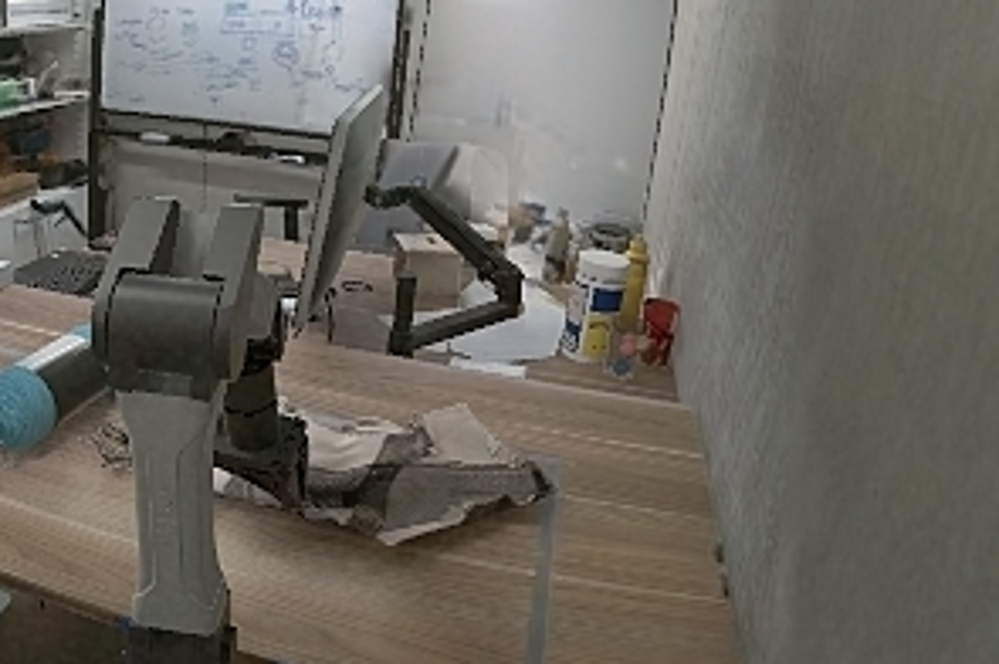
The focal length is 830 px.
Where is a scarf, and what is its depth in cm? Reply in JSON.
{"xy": [364, 482], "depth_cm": 91.3}
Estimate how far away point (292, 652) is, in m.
0.744
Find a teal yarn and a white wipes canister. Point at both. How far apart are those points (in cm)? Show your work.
Teal yarn: pixel (5, 394), depth ≈ 97.0 cm
White wipes canister: pixel (587, 343), depth ≈ 162.1 cm
Offset across the image ≈ 87.0 cm
Depth offset = 162.1 − 97.0 = 65.1 cm
Straight-line distance = √(offset across the image² + depth offset²) = √(87.0² + 65.1²) = 108.7 cm
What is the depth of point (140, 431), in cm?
50.8
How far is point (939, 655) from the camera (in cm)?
38.7
